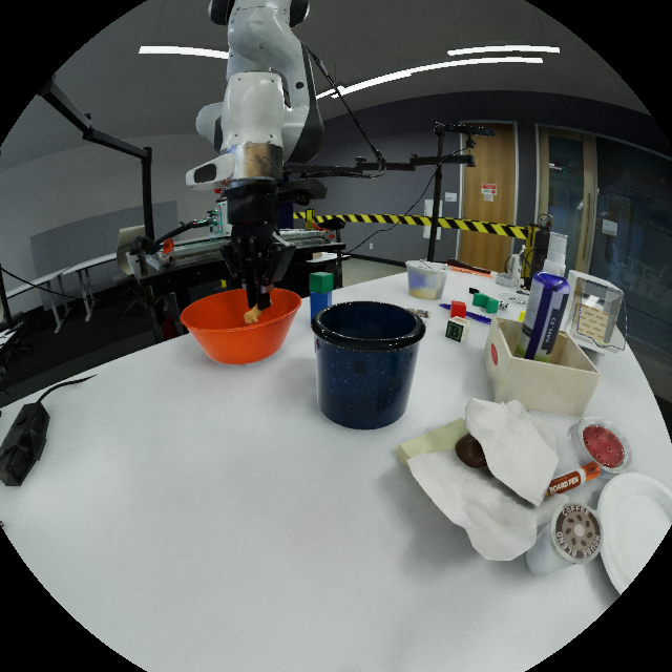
What's farther from the viewpoint: the spot at (271, 605) or the dark blue mug at (363, 396)?
The dark blue mug at (363, 396) is the farther one.
Find the distance between the crumpled white tissue at (518, 506) and the camera.
Roughly 124mm from the viewpoint.
Tell me the distance from the viewpoint to the coffee pod at (562, 528).
87mm or so.
Estimate how far from the lens the spot at (466, 489) is.
146mm or so.
What depth would a depth sensor at the camera report for the spot at (209, 510)?
152mm.
Is the spot at (189, 348) set back farther from the camera than the spray bottle at (541, 317)?
yes
The dark blue mug at (363, 396) is how far from the spray bottle at (541, 317)?
Around 230mm.
